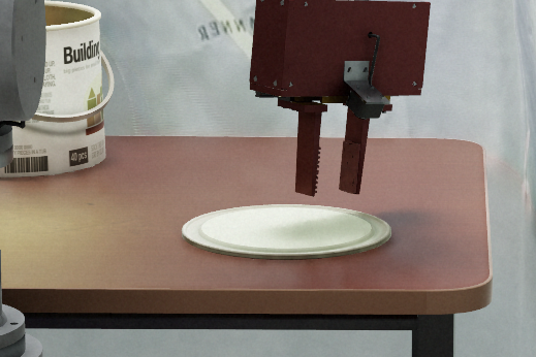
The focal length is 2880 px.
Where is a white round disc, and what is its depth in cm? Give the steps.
Location: (345, 226)
Endpoints: (181, 232), (391, 232)
Span in pixels = 391 - 181 = 210 px
Actual span ≈ 18.0 cm
Distance from the camera = focal length * actual span / span in pixels = 2880 * 18.0 / 210 = 246.9 cm
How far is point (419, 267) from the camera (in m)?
2.371
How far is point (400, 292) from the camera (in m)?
2.301
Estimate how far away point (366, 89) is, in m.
2.461
